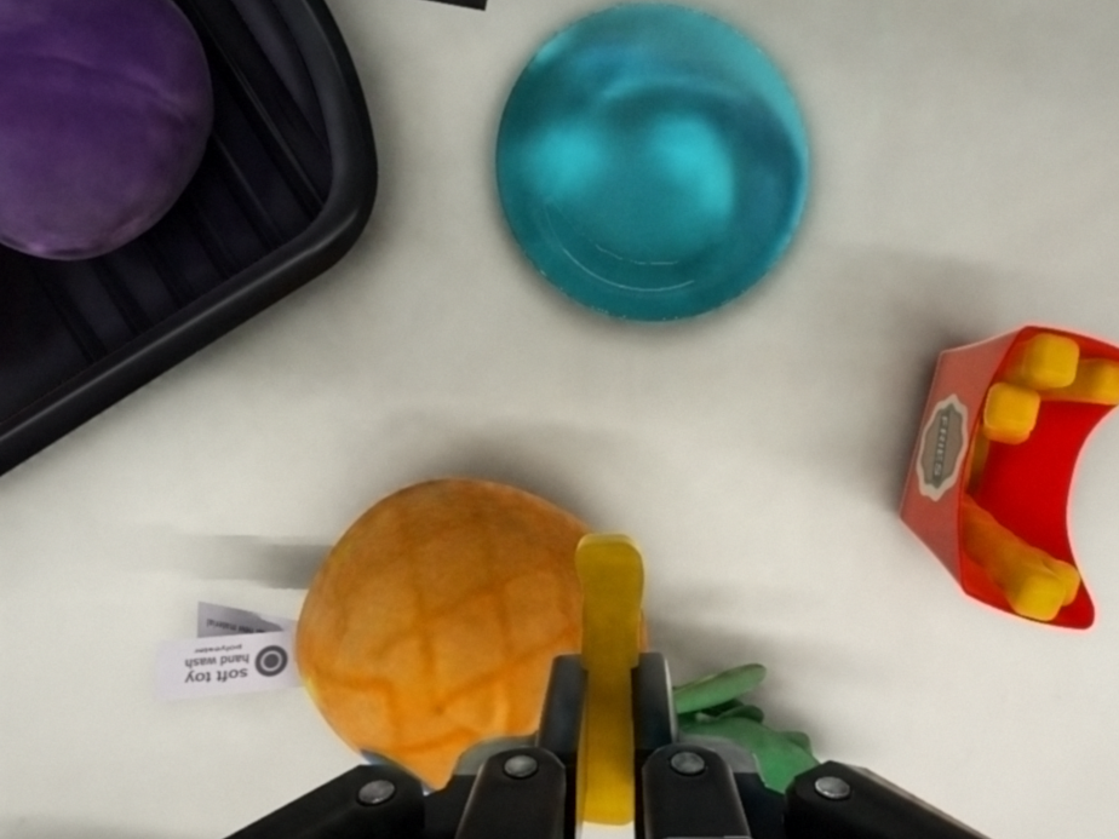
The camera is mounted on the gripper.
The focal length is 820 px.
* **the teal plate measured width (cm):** 10.4
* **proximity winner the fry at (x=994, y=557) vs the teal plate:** fry
